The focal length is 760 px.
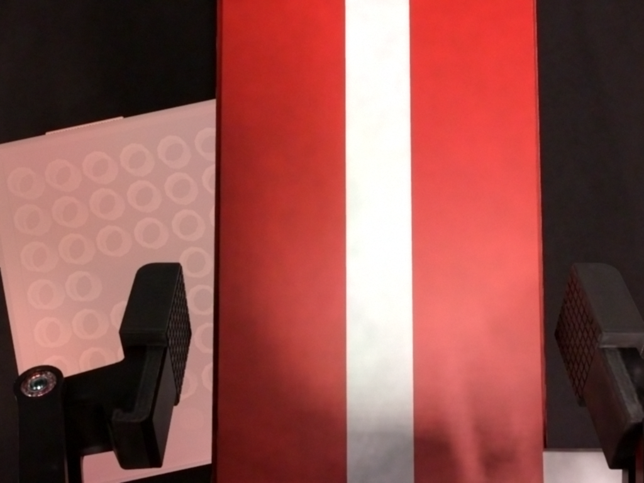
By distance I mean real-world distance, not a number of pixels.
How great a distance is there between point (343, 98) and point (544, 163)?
109 mm

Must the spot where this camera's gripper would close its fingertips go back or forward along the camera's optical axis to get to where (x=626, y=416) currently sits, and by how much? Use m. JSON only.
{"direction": "back", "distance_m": 0.028}

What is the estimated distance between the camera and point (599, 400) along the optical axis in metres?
0.124

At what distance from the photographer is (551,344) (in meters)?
0.226

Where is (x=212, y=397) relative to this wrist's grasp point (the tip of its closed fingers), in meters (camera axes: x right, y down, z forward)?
(-0.030, 0.017, 0.000)

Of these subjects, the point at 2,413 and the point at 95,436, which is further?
the point at 2,413

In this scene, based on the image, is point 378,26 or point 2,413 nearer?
point 378,26

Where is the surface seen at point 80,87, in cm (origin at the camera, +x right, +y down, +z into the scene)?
(-7.5, -4.7, 23.4)

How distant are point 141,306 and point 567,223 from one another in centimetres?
14.6

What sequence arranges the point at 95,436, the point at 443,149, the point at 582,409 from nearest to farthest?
the point at 95,436, the point at 443,149, the point at 582,409

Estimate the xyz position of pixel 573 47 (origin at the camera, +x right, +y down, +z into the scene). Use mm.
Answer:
(77, -60, 234)

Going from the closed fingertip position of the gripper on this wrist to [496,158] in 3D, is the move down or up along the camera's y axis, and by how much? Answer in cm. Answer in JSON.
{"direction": "up", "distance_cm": 2.7}

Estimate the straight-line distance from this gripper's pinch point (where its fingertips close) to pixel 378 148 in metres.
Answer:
0.029

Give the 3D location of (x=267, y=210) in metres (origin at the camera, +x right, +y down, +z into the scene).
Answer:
(-0.010, -0.006, 0.141)

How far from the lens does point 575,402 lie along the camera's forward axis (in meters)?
0.224

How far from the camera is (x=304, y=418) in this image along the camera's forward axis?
138mm

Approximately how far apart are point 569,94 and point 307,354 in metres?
0.139

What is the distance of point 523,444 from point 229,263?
6.3cm

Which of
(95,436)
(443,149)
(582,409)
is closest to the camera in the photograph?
(95,436)

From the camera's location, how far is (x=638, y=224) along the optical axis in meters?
0.229

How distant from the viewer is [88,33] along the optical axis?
0.774 ft

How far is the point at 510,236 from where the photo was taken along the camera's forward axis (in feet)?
0.460

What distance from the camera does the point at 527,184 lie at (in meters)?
0.141

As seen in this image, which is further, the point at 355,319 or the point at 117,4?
the point at 117,4

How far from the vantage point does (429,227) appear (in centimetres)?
14.1

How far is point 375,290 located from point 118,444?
0.052m
